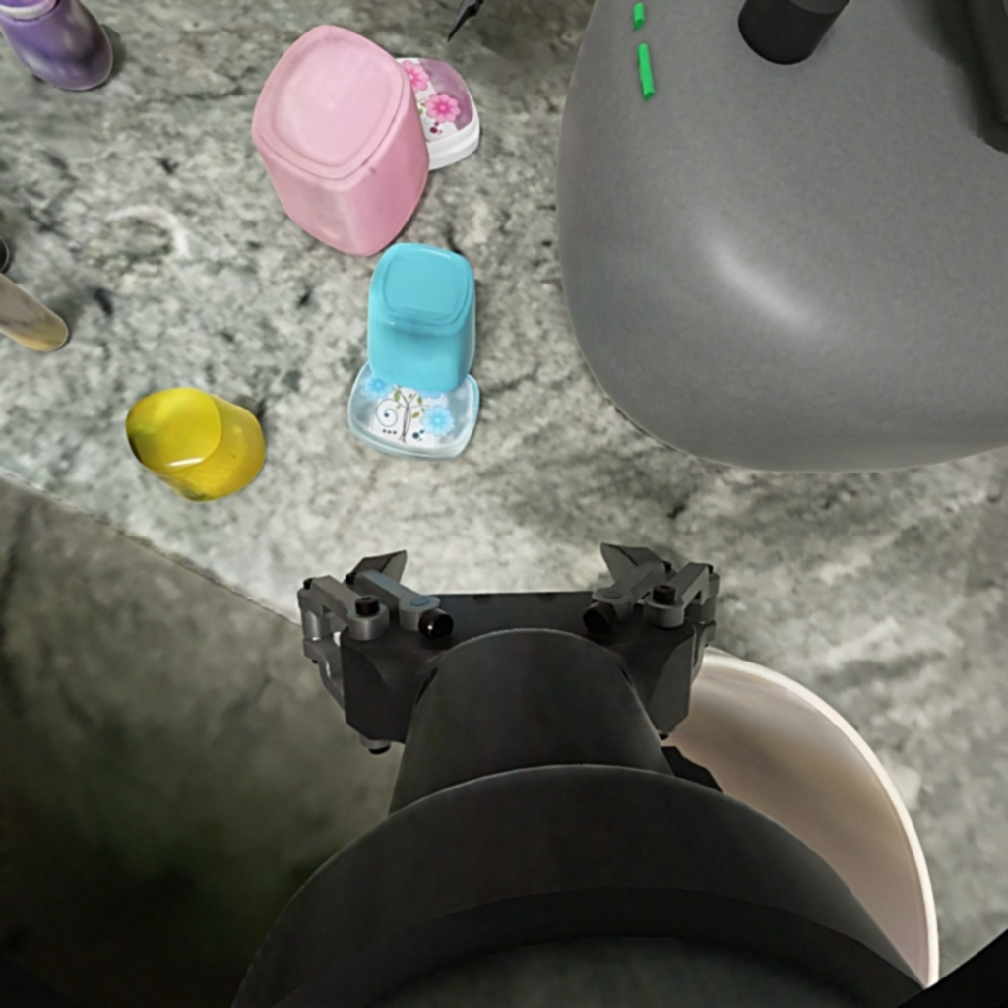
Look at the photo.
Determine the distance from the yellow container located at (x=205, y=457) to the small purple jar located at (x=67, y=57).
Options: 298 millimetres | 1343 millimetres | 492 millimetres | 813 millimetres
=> 492 millimetres
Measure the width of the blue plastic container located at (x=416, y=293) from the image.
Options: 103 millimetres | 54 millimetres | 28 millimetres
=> 103 millimetres
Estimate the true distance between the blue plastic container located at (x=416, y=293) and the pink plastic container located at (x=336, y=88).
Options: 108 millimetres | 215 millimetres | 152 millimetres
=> 215 millimetres
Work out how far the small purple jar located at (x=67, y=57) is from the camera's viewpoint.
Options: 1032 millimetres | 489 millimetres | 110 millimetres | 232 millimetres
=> 489 millimetres
